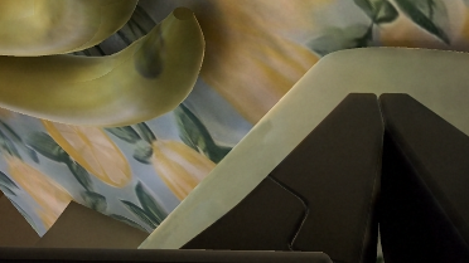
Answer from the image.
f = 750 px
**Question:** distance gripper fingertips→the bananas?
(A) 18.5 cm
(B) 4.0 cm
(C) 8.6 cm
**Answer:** A

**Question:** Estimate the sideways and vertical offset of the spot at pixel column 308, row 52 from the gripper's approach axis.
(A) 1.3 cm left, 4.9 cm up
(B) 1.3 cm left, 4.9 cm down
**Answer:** B

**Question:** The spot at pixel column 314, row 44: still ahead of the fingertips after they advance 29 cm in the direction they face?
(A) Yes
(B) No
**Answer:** B

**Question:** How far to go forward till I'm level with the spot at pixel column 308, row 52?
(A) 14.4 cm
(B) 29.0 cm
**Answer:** A

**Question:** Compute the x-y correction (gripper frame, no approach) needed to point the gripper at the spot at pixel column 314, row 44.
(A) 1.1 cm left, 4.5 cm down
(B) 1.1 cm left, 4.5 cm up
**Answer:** A

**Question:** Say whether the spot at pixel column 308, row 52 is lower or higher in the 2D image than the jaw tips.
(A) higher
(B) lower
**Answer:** A

